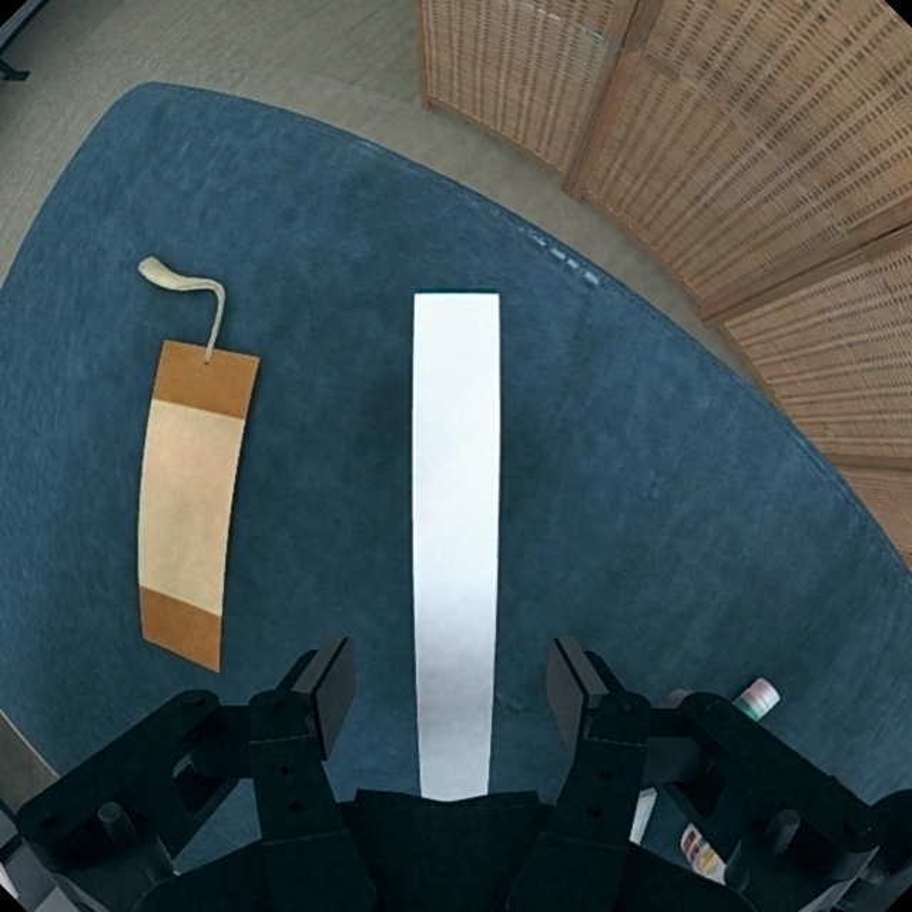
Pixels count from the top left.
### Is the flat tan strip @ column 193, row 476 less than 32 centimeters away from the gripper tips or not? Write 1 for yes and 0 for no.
1

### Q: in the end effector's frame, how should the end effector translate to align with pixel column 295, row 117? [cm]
10.8 centimeters to the left / 29.6 centimeters up.

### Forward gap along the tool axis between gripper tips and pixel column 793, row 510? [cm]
Roughly 9.9 centimeters.

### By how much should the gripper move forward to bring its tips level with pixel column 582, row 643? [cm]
Roughly 10.3 centimeters.

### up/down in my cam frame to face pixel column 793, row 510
Up.

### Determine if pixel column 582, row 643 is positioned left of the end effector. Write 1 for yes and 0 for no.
0

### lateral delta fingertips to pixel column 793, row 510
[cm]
22.2 centimeters to the right.

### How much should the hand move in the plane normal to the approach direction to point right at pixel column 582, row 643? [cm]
7.5 centimeters to the right / 4.4 centimeters down.

